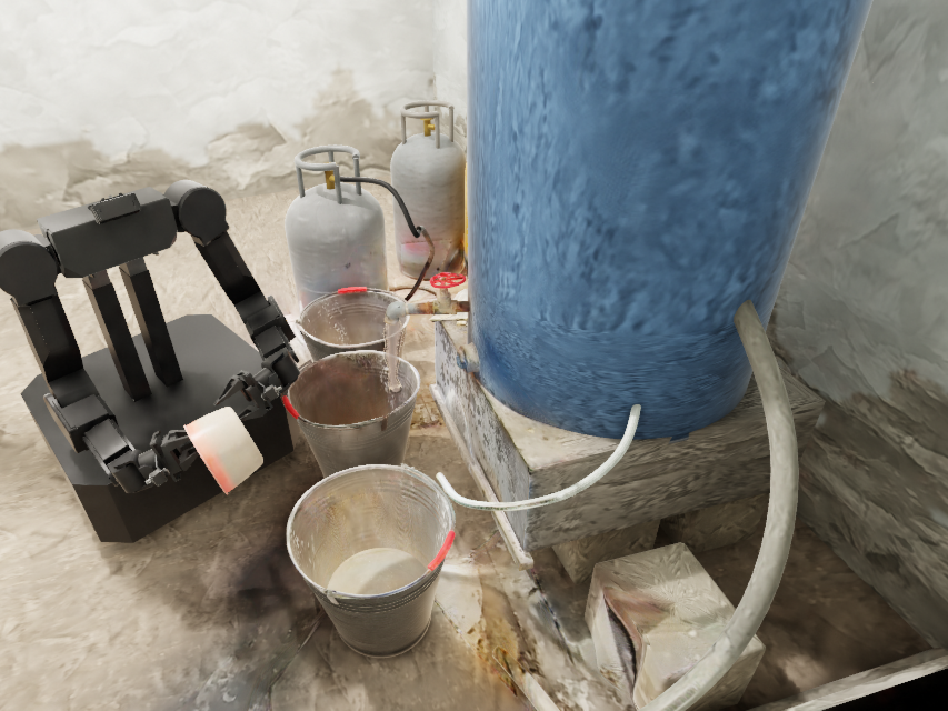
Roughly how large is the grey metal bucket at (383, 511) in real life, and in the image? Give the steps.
Actual size ≈ 37.5 cm
Opposite edges: (334, 473), (430, 622)
Size in pixels = sqrt((430 - 334)^2 + (622 - 473)^2) = 177 px
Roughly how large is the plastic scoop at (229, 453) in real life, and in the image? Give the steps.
Actual size ≈ 14.5 cm
Opposite edges: (206, 415), (245, 478)
Size in pixels = sqrt((245 - 206)^2 + (478 - 415)^2) = 74 px
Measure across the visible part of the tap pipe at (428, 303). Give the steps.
Actual size ≈ 15.4 cm
Opposite edges: (385, 312), (455, 299)
Size in pixels = sqrt((455 - 385)^2 + (312 - 299)^2) = 71 px
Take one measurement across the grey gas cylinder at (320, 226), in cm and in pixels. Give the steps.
Actual size ≈ 32.7 cm
Opposite edges: (285, 233), (383, 216)
Size in pixels = sqrt((383 - 285)^2 + (233 - 216)^2) = 99 px
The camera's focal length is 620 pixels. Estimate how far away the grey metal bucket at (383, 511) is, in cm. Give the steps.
Distance = focal length * actual size / size in pixels = 620 * 37.5 / 177 = 131.4 cm
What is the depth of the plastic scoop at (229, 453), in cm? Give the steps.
Distance = focal length * actual size / size in pixels = 620 * 14.5 / 74 = 121.5 cm
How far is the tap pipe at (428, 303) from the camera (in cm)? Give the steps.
Distance = focal length * actual size / size in pixels = 620 * 15.4 / 71 = 134.5 cm
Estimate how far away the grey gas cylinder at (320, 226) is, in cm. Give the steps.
Distance = focal length * actual size / size in pixels = 620 * 32.7 / 99 = 204.8 cm
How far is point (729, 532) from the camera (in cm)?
147.6
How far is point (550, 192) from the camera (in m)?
0.986
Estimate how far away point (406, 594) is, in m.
1.150
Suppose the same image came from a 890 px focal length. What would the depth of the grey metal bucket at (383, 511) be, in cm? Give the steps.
Distance = focal length * actual size / size in pixels = 890 * 37.5 / 177 = 188.6 cm
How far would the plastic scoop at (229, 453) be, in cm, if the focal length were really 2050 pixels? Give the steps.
Distance = focal length * actual size / size in pixels = 2050 * 14.5 / 74 = 401.7 cm
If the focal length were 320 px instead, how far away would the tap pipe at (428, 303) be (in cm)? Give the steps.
Distance = focal length * actual size / size in pixels = 320 * 15.4 / 71 = 69.4 cm
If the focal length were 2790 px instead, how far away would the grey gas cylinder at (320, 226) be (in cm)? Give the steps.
Distance = focal length * actual size / size in pixels = 2790 * 32.7 / 99 = 921.5 cm
